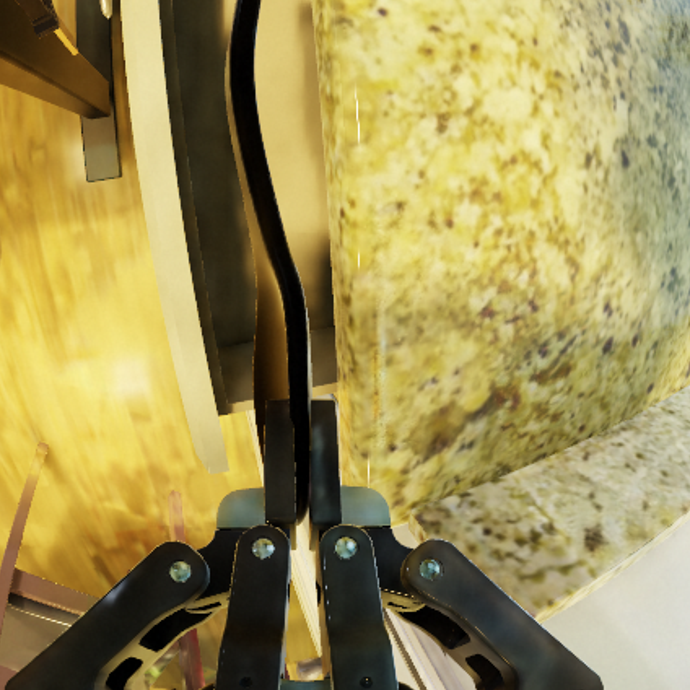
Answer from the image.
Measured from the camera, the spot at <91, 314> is 98.5cm away.
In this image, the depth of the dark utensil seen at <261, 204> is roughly 13.4cm.
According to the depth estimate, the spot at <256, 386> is 17.5cm from the camera.
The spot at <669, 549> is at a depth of 22.4cm.
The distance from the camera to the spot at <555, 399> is 27.4cm.
